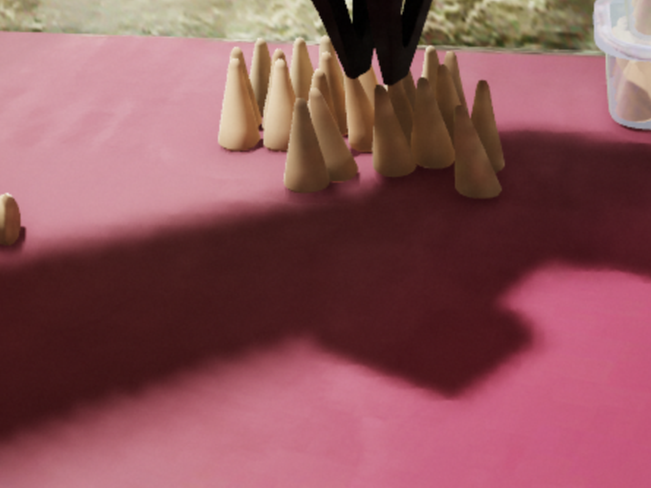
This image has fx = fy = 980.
<question>distance camera the tan incense cone seen at [389, 152]
Measure in mm. Number only.</question>
<answer>403</answer>
<question>Camera-to-pixel [400, 72] range, in mm? Number only.</question>
<answer>383</answer>
<question>How far into the scene is pixel [328, 164], counting from the camera, in mm? Number only.</question>
<answer>402</answer>
<question>For this image, determine the depth of pixel [242, 103]. Measure in mm. Number only.</question>
<answer>429</answer>
